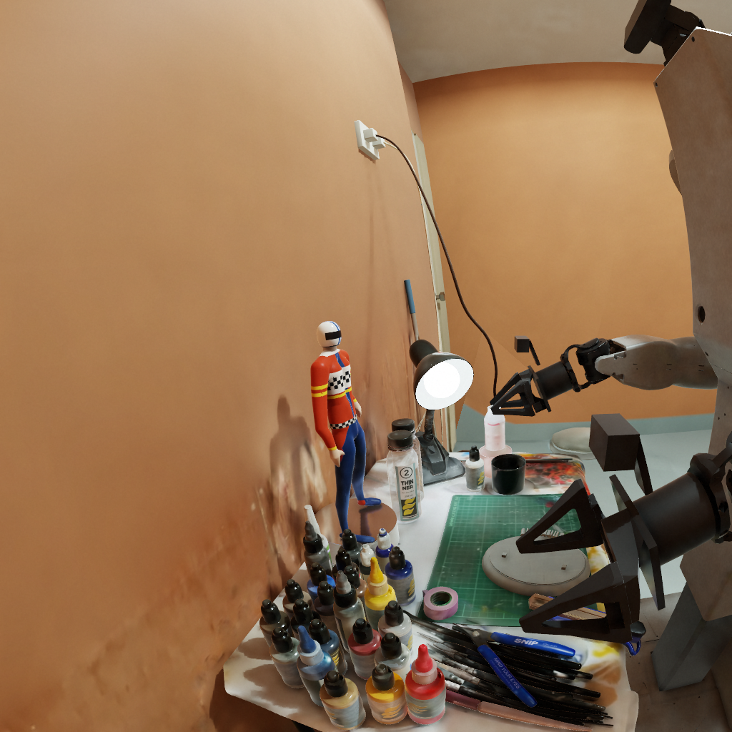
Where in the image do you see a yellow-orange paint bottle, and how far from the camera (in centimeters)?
(389, 706), 23.4 centimeters

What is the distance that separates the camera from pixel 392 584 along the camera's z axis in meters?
0.40

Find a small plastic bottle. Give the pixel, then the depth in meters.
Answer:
(491, 430), 0.674 meters

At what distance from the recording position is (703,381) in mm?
513

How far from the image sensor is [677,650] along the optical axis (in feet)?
1.37

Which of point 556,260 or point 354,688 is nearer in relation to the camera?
point 354,688

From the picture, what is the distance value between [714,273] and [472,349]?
205.3 cm

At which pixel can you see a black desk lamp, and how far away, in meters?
(439, 381), 0.623 meters

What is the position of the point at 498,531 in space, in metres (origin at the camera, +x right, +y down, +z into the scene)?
(0.204, 0.255, 0.522)

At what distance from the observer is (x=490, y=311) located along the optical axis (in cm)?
229.2

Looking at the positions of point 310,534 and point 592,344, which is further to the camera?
point 592,344

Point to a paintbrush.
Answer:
(477, 695)

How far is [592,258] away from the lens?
6.467 feet

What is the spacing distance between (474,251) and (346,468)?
208.1 cm

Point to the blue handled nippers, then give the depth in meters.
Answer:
(479, 637), 0.322 meters

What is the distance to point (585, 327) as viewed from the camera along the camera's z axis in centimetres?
208.4

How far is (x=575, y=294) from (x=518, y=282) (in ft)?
1.23

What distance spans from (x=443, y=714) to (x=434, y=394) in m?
0.48

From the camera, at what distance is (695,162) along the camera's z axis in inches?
12.95

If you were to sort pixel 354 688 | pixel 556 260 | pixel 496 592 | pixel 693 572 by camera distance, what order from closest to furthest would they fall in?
pixel 354 688
pixel 496 592
pixel 693 572
pixel 556 260

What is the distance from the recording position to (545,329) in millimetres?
2186

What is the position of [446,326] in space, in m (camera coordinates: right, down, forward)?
(0.509, -0.251, 2.356)
